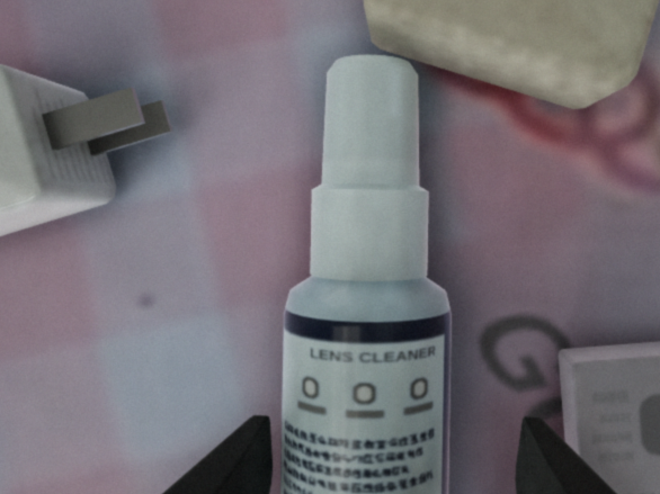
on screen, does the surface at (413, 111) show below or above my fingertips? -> In the shot, the surface at (413, 111) is above the fingertips.
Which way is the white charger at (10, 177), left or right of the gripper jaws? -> Should be left.
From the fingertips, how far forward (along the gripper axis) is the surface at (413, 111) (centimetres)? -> About 2 cm along the axis.
